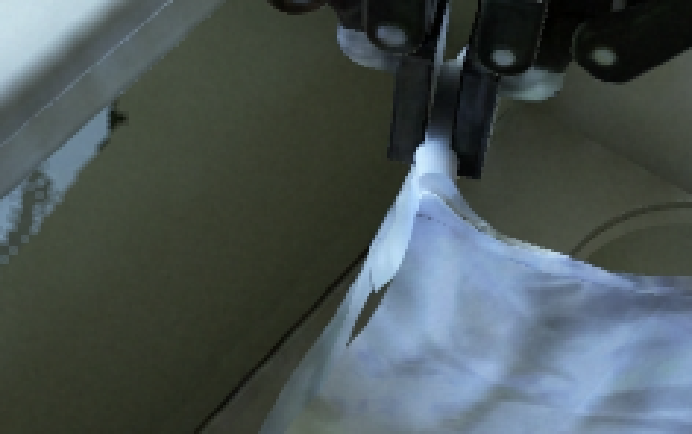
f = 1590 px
- closer: pixel 13,321 or pixel 277,268: pixel 13,321
- pixel 13,321 → pixel 236,177 length (inches): 4
- more distant: pixel 180,224 or pixel 347,282: pixel 347,282
- sensor-to-pixel 552,192 distance (inches): 26
- pixel 341,98 z distance from camera (inches): 22
- estimated depth of pixel 236,177 (inches): 21
